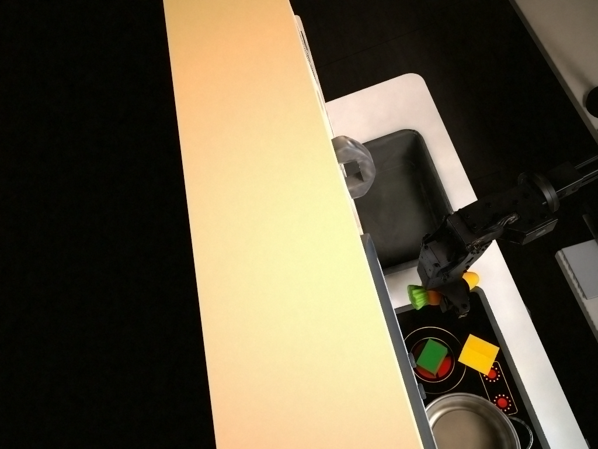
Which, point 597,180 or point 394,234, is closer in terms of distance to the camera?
point 394,234

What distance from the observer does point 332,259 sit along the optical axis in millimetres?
337

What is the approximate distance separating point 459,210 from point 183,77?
29.3cm

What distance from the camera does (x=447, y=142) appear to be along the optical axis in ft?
2.601

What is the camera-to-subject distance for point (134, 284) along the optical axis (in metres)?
1.525

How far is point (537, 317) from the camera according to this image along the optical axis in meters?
1.158

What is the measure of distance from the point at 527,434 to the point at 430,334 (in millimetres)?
167

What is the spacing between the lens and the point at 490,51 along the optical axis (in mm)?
1490

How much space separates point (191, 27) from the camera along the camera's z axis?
1.568ft

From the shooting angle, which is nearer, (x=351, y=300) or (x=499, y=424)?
(x=351, y=300)

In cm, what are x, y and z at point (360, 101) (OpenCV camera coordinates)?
(11.3, -22.6, 87.5)

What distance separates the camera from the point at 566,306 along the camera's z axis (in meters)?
1.149

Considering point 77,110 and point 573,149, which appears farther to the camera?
point 77,110

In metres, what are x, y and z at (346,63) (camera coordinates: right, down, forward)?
(0.162, -0.553, 1.637)

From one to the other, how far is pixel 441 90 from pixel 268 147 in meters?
1.241

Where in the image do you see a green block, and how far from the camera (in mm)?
[433, 359], 630 mm

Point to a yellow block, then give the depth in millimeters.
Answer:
(475,353), 618 millimeters

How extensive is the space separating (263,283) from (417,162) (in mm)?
575

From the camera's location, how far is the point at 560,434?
0.592 m
